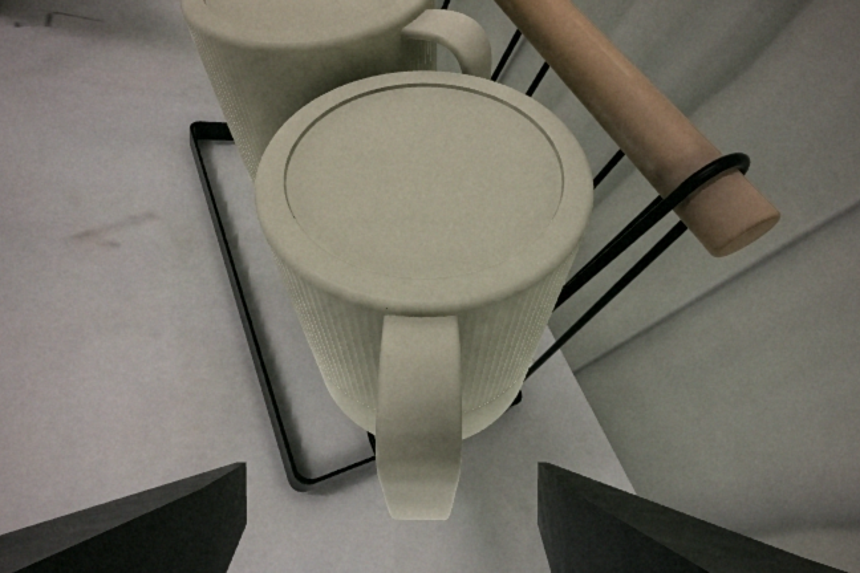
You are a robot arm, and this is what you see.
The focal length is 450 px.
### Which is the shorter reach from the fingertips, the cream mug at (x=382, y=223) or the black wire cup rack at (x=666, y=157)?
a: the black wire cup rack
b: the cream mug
b: the cream mug

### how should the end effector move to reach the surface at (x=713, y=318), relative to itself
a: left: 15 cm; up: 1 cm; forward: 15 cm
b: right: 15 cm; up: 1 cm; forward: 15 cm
b: right: 15 cm; up: 1 cm; forward: 15 cm

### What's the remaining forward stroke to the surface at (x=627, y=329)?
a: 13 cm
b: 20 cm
b: 20 cm

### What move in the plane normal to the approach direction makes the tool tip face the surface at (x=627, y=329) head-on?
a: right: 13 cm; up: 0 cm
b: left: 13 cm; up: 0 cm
a: right: 13 cm; up: 0 cm

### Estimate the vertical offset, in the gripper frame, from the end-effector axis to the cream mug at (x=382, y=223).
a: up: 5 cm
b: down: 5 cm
a: up: 5 cm

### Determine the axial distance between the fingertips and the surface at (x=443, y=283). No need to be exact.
2 cm.

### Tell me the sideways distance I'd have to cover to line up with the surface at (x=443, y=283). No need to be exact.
Right: 1 cm.

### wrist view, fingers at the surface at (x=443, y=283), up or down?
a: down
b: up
b: up

